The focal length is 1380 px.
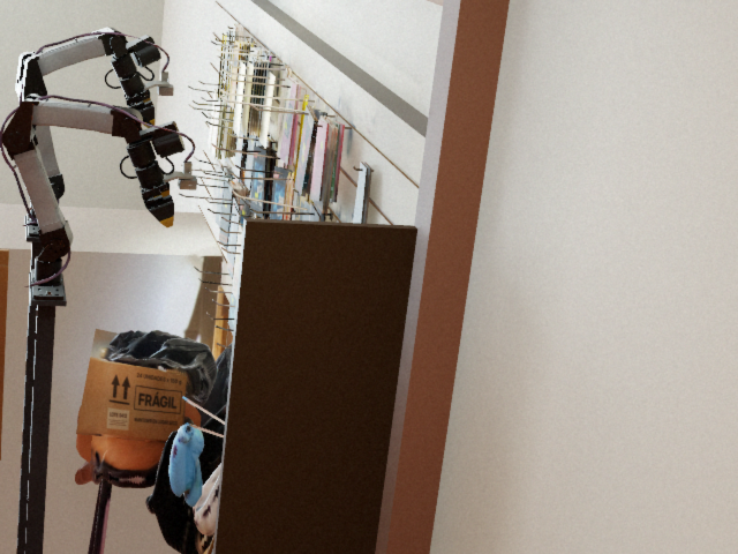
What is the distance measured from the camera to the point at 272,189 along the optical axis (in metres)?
3.366

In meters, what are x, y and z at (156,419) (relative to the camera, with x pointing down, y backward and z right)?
(0.411, -3.993, -0.615)

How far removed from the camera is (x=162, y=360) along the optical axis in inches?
156.39

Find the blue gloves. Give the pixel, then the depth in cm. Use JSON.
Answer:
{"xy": [187, 435], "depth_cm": 301.6}

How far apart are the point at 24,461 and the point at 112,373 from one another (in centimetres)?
34.5

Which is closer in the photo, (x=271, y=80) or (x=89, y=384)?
(x=271, y=80)

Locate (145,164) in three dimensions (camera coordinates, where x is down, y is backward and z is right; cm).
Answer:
(-25.9, -318.2, -51.4)

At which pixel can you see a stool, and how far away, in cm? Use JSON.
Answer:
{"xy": [102, 454], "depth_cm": 404.4}

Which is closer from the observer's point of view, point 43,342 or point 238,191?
point 43,342

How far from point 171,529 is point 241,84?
1314 millimetres

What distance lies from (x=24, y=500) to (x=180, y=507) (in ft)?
1.498

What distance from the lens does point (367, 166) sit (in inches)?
105.35

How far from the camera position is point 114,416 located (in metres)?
3.986

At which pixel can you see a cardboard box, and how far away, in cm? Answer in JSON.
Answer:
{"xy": [156, 416], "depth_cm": 398.9}

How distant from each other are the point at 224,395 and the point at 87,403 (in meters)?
0.427

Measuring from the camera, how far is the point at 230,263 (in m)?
3.712

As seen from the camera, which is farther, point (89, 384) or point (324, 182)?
point (89, 384)

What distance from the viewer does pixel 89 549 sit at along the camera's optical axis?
4.402 m

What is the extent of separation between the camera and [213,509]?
3.193 m

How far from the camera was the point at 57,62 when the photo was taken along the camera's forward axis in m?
3.585

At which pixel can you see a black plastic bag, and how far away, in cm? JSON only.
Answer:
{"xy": [187, 351], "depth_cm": 404.6}
